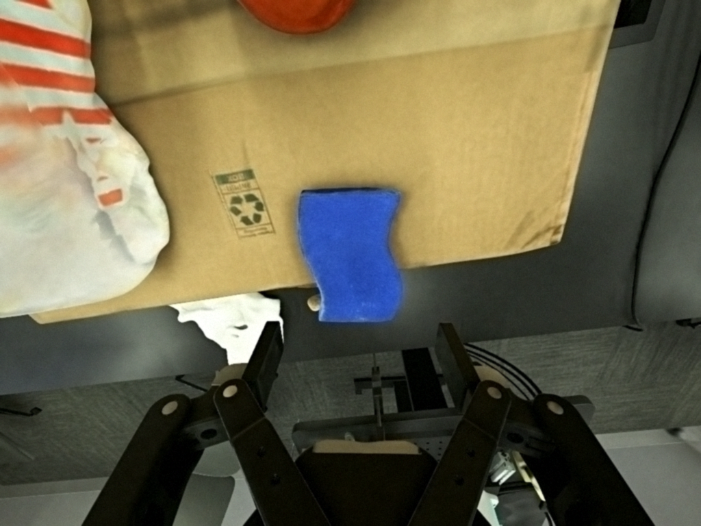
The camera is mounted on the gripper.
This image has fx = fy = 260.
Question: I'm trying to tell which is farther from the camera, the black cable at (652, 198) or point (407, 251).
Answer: black cable at (652, 198)

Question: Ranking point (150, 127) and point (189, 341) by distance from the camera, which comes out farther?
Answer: point (189, 341)

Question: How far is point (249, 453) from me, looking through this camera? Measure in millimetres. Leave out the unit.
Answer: 74

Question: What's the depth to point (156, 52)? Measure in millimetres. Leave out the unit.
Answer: 144

